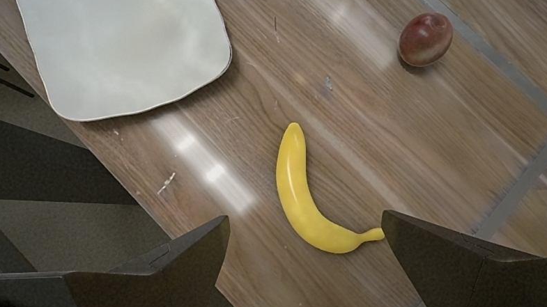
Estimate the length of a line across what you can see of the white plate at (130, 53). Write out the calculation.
Real span ≈ 21.2 cm
Edge pixels: (34, 56), (214, 1)
Span in pixels = sqrt((214 - 34)^2 + (56 - 1)^2) = 188 px
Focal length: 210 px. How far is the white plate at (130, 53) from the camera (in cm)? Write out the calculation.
Depth = focal length * real span / span in pixels = 210 * 21.2 / 188 = 23.7 cm
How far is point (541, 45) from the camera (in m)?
0.313
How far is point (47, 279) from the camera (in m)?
0.035
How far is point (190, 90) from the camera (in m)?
0.246
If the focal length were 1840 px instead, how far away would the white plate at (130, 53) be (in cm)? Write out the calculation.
Depth = focal length * real span / span in pixels = 1840 * 21.2 / 188 = 207.5 cm
